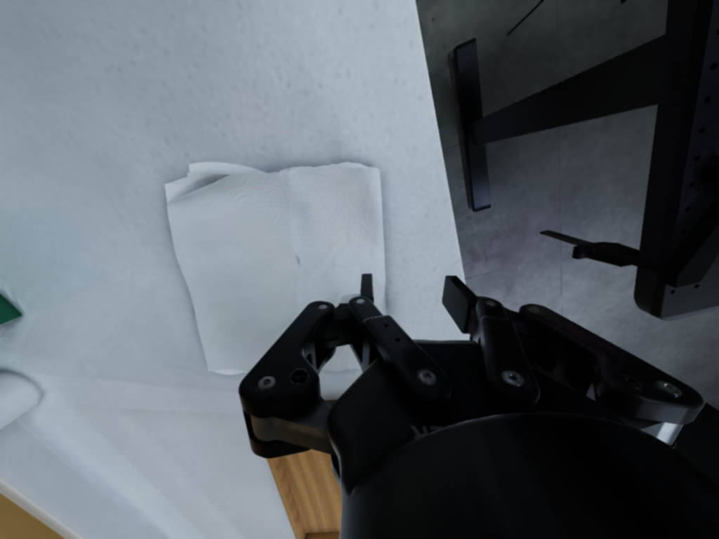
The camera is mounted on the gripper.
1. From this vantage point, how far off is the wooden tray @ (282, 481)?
343 millimeters.
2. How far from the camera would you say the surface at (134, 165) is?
213 millimeters.
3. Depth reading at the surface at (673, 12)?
257 millimeters.
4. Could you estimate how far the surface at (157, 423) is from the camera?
332 millimeters.
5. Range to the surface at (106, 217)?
230 millimeters.
